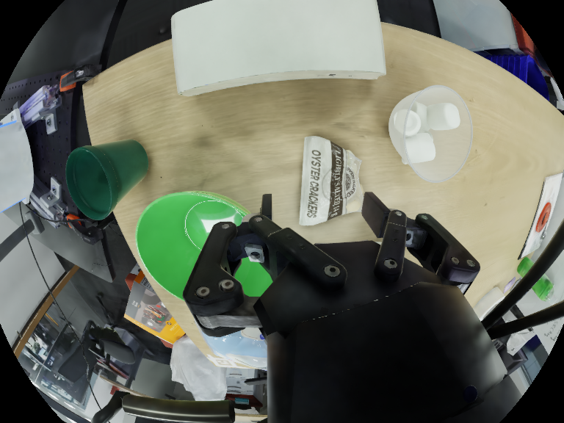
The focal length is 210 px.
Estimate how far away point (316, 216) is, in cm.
22.9
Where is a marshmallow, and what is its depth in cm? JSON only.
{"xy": [444, 117], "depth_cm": 14.1}
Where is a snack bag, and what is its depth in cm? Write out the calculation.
Position in the image: (333, 199)
Endpoints: (301, 180), (360, 183)
Span in pixels = sqrt((360 - 301)**2 + (183 - 180)**2) = 59 px
Real span ~ 6.2 cm
Distance = focal length * real span / span in pixels = 210 * 6.2 / 59 = 22.1 cm
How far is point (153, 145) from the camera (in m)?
0.203
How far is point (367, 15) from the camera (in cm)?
10.1
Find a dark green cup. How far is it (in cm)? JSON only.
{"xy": [99, 191], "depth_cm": 17.6}
